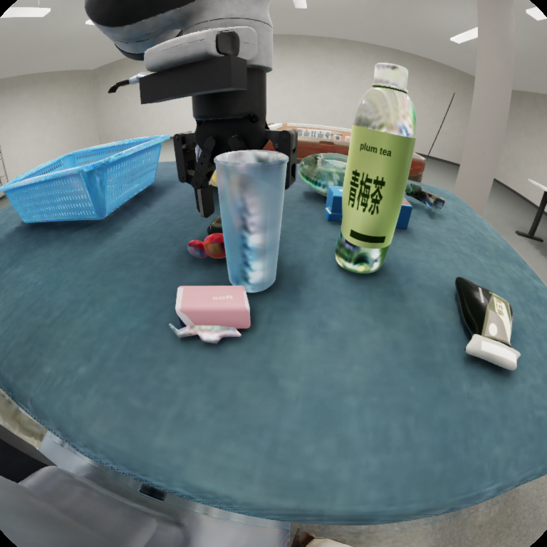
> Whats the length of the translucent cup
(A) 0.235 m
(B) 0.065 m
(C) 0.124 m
C
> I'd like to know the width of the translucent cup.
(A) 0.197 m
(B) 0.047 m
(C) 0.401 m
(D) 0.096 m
B
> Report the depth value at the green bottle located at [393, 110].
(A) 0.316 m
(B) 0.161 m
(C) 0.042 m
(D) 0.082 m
B
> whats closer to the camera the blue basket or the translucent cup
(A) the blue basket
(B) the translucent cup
B
